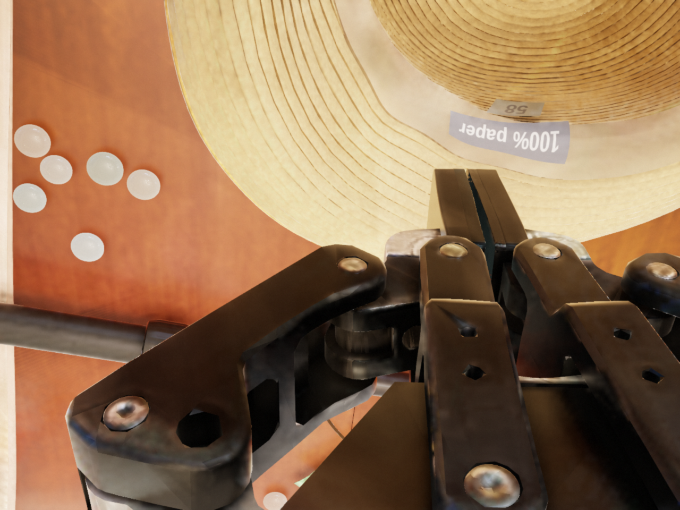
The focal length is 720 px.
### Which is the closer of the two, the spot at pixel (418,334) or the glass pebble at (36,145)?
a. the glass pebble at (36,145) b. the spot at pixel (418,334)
b

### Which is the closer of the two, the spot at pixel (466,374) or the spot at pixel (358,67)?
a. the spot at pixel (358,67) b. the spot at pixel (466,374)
b

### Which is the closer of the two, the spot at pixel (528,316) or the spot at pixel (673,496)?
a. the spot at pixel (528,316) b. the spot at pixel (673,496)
b

